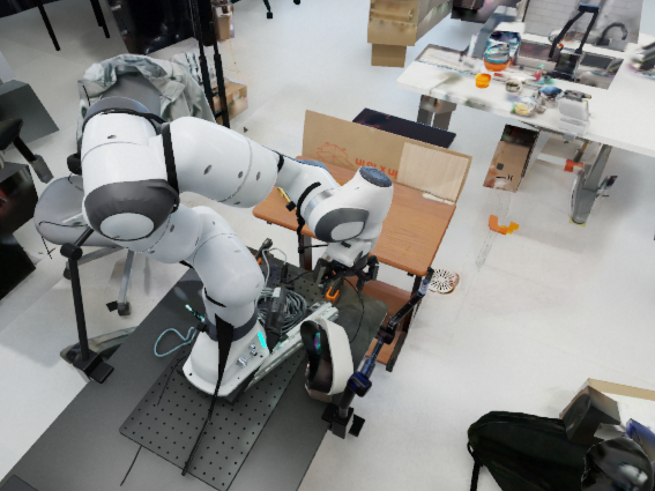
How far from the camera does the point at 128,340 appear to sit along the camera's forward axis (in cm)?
131.1

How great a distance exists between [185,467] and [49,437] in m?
0.35

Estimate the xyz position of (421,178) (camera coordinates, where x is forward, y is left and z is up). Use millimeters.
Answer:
(1659, -316, 227)

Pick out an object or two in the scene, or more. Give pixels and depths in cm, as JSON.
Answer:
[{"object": "brown cardboard sheet", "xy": [379, 147], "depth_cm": 167.1}, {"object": "rucksack", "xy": [525, 465], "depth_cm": 168.2}, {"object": "grey cable", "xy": [299, 318], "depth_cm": 133.5}, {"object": "white curved shell", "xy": [330, 361], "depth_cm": 111.4}, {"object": "light rectangular panel", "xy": [440, 168], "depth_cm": 160.9}]

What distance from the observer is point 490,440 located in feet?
5.70

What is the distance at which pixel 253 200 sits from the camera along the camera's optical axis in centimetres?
75.5

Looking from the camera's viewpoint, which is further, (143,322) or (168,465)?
(143,322)

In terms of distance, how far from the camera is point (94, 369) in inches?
48.53

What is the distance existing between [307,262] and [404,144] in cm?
73.0

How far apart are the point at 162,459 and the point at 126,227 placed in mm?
705

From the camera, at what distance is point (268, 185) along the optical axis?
75.5 centimetres

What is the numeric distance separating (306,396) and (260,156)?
70.3 cm

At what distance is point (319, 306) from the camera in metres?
1.33

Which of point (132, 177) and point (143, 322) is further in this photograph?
point (143, 322)

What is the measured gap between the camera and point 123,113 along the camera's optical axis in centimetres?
68.2

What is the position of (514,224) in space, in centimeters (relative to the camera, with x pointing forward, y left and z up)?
(262.5, -99.7, 11.1)

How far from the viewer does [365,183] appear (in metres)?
0.91

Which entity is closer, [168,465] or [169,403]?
[168,465]
